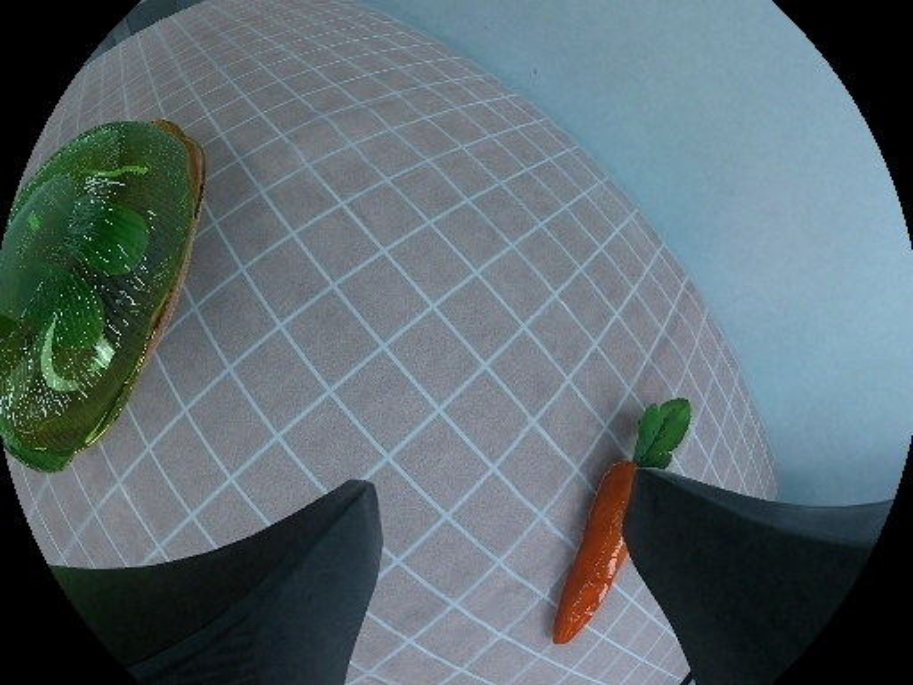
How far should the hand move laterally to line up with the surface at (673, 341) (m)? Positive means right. 0.188
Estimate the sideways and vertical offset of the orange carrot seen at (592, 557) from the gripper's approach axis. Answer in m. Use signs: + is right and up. (0.074, -0.105)
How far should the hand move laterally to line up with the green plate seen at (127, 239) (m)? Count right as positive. -0.162
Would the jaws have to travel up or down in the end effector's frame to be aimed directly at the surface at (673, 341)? up
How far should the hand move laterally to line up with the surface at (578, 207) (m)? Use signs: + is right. 0.097
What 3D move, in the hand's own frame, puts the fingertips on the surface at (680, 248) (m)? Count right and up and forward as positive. (0.237, 0.124, 0.229)
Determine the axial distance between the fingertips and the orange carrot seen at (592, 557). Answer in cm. 8.1
